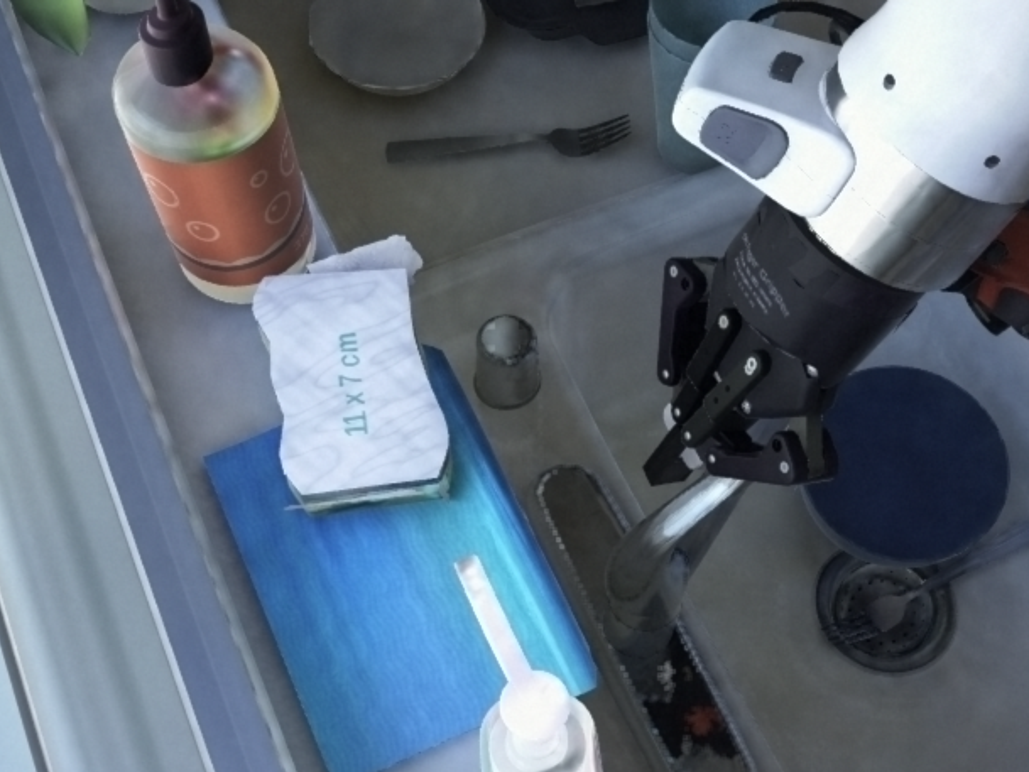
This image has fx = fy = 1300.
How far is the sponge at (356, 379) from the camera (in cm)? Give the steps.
True size ≈ 6.8 cm
Edge pixels: (275, 392), (428, 368)
Apparent size = √((428 - 275)² + (392 - 368)²) = 155 px
Distance = focal length × true size / apparent size = 1300 × 6.8 / 155 = 57.0 cm
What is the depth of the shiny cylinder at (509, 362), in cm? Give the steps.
True size ≈ 4.2 cm
Edge pixels: (474, 362), (538, 362)
Apparent size = 538 - 474 = 64 px
Distance = focal length × true size / apparent size = 1300 × 4.2 / 64 = 85.3 cm
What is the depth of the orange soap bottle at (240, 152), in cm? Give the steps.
True size ≈ 6.4 cm
Edge pixels: (149, 191), (290, 132)
Apparent size = √((290 - 149)² + (191 - 132)²) = 153 px
Distance = focal length × true size / apparent size = 1300 × 6.4 / 153 = 54.4 cm
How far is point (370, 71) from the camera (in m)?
1.025
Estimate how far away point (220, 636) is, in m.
0.478
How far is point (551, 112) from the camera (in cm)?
102.2
